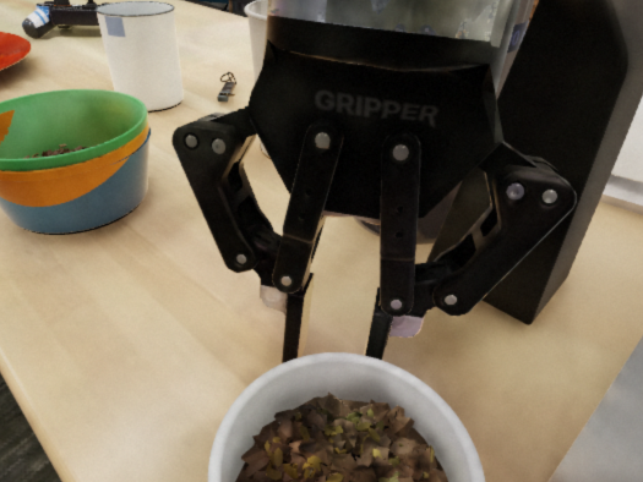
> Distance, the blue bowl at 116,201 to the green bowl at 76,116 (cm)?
10.0 cm
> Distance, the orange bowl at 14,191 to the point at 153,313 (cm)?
11.8 cm
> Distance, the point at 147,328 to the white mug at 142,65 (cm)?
31.0 cm
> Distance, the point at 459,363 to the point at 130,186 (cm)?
23.9 cm
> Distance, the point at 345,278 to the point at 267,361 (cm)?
7.8 cm
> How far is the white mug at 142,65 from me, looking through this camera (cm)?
44.8 cm
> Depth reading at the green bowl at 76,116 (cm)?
35.6 cm
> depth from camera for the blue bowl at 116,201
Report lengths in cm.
31.0 cm
